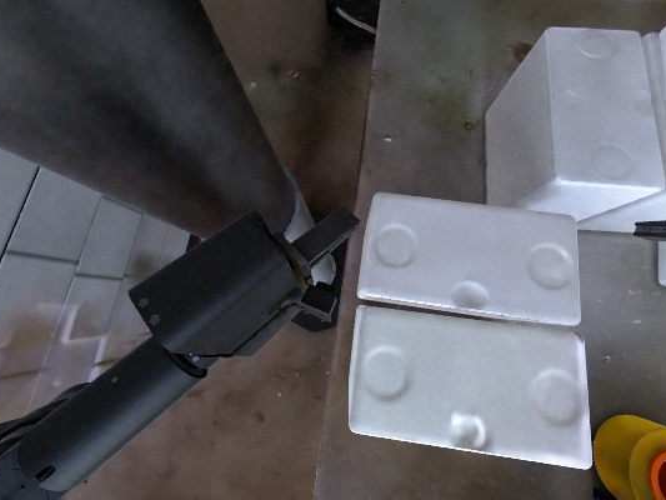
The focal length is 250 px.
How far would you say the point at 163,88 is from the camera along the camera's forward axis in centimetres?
14.2

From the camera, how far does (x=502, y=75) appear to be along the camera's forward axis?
0.480m

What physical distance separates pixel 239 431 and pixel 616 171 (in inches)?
55.15

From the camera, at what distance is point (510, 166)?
1.192 feet

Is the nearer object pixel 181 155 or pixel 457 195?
pixel 181 155

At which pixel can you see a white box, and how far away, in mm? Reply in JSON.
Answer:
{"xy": [496, 119], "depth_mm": 416}

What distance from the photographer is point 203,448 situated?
1.098 m

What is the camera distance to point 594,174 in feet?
0.887

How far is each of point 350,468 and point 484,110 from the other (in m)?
0.643

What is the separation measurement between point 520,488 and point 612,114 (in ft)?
1.638

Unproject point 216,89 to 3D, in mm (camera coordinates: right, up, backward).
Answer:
(-79, 110, -176)

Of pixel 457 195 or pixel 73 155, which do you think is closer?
pixel 73 155

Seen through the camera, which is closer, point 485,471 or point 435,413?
point 435,413

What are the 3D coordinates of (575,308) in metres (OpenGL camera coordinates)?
(0.244, -0.058, -0.244)

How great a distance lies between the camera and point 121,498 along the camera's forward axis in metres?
1.081

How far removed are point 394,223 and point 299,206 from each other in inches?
7.25

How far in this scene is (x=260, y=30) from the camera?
5.099ft

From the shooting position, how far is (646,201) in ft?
0.978
